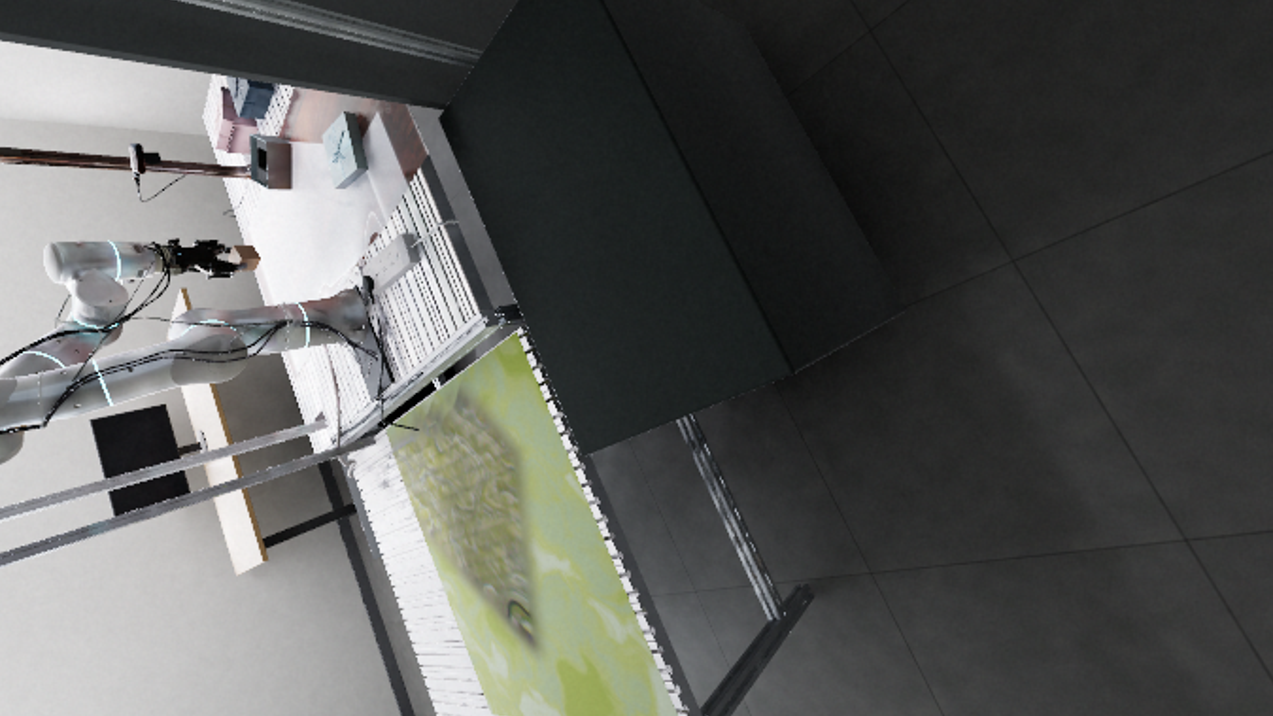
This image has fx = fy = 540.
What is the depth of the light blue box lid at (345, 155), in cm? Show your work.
Real size ≈ 16.0 cm
Edge pixels: (337, 119), (352, 182)
Apparent size = √((352 - 337)² + (182 - 119)²) = 65 px
Distance from the camera = focal length × real size / apparent size = 540 × 16.0 / 65 = 132.9 cm
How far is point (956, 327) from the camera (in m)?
1.22
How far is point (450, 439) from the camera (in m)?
1.52
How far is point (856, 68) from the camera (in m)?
1.27
